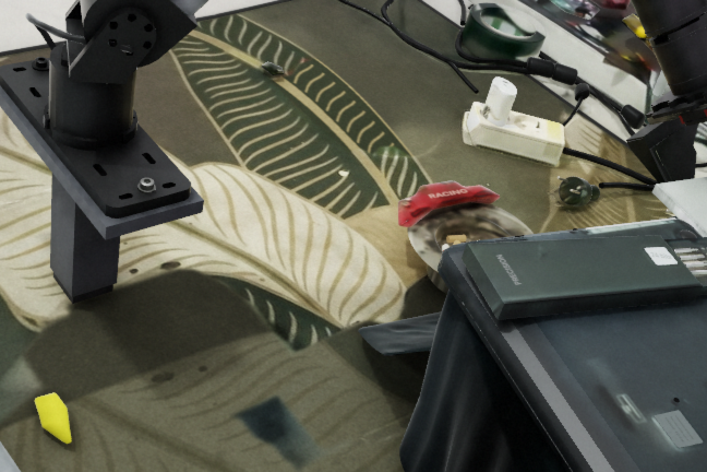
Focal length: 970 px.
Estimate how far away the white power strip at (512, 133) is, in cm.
122.5
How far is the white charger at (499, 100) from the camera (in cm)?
113.9
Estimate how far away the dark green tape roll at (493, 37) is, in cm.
139.1
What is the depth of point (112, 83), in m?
0.71
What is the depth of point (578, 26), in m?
1.44
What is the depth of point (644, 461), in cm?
55.1
